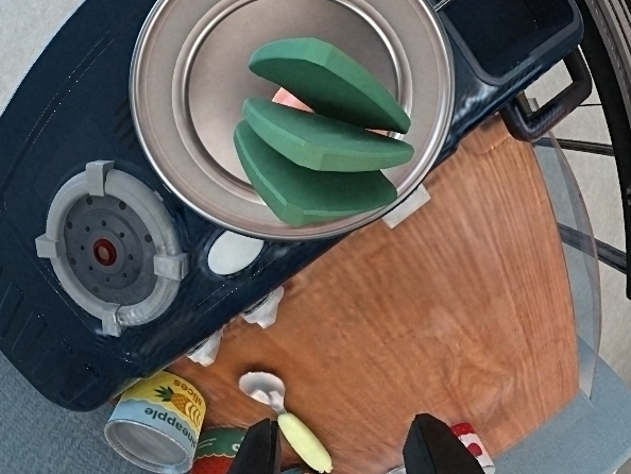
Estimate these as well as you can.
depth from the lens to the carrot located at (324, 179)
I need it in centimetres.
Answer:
3.5 centimetres
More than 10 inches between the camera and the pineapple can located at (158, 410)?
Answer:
nope
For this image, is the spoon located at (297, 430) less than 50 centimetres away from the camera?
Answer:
yep
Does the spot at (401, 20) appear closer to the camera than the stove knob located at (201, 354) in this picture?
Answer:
yep
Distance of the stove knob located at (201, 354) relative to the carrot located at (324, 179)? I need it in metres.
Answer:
0.162 metres
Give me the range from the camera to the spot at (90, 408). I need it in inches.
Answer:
6.4 inches
